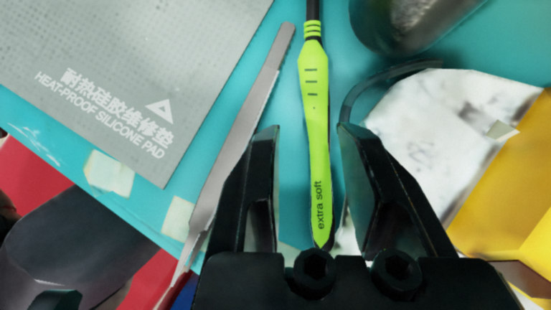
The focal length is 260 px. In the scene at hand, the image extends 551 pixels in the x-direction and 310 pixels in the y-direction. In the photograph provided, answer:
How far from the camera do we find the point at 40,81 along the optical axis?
166mm

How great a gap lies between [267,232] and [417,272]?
1.77 inches

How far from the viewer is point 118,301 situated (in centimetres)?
23.2

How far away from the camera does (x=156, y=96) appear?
160 millimetres

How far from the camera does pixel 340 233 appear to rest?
0.14 meters

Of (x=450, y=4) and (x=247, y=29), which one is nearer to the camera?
(x=450, y=4)

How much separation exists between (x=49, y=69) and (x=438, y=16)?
0.22 metres

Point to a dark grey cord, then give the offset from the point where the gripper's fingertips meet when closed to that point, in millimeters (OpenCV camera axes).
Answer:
[343, 117], offset (25, -10, 37)

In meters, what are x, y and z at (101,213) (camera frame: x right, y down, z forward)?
(-0.143, 0.048, 0.211)

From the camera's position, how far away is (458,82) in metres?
0.14

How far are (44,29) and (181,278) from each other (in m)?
0.32

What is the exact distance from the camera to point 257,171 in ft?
0.23

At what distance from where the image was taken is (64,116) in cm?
16.5

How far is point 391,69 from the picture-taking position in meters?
0.14

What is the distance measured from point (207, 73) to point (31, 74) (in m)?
0.12

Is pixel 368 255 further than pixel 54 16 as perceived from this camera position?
No

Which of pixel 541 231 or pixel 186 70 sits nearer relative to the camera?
pixel 541 231

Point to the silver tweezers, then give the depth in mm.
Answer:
(199, 229), 135 mm

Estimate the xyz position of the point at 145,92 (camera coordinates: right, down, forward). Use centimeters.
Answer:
(-8.2, -3.9, 16.1)
